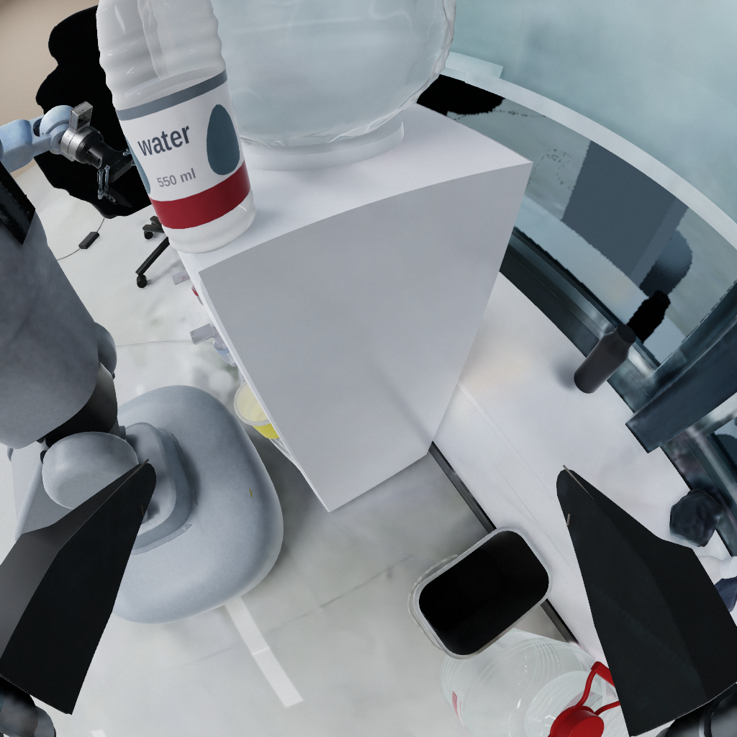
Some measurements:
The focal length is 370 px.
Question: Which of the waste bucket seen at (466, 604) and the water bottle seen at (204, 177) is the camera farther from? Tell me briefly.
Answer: My answer is the waste bucket.

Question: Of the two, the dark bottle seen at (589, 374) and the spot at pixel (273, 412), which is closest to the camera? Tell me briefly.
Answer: Going with the spot at pixel (273, 412).

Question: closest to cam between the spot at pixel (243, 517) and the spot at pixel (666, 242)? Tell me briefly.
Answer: The spot at pixel (666, 242) is closer to the camera.

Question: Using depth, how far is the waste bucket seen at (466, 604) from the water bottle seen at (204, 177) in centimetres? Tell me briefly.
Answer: 98.4 cm

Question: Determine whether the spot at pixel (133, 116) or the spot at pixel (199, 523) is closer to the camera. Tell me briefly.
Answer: The spot at pixel (133, 116) sits closer.

